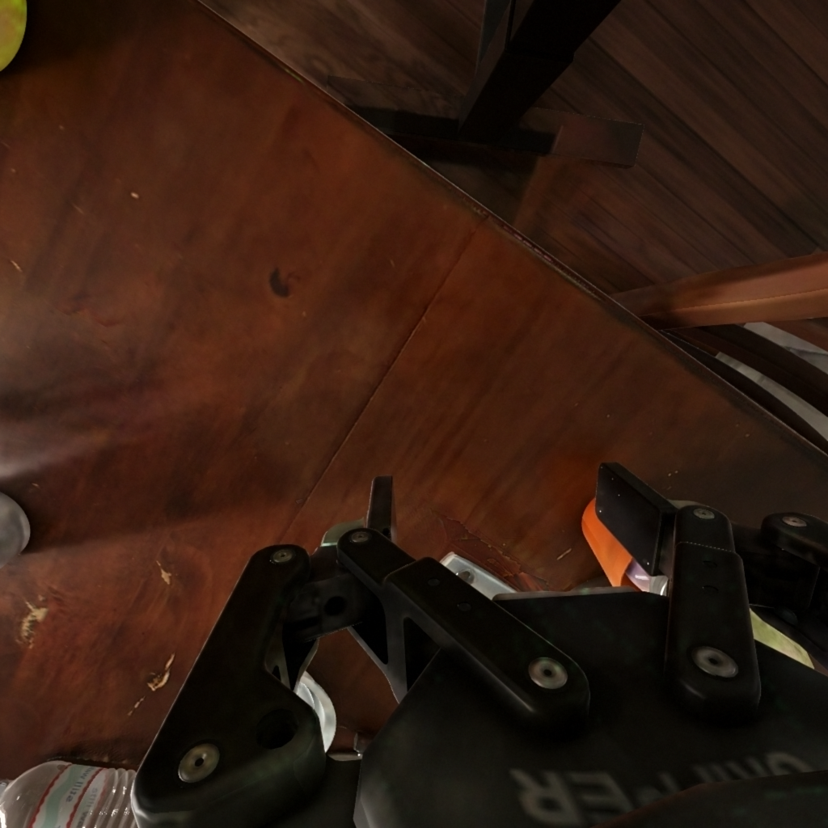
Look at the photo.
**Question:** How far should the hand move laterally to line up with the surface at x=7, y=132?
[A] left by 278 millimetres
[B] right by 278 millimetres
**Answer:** A

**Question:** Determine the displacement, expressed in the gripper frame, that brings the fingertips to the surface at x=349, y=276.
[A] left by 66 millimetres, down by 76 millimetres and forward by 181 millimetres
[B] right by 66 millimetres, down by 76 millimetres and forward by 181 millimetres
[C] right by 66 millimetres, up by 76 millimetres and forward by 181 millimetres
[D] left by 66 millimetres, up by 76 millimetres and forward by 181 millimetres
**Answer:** D

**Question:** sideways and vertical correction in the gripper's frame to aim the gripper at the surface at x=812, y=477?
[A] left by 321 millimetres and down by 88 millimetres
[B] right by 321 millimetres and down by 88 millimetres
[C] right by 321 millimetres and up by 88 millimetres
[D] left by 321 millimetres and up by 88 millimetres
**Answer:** B

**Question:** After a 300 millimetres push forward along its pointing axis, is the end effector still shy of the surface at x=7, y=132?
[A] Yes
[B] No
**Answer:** B

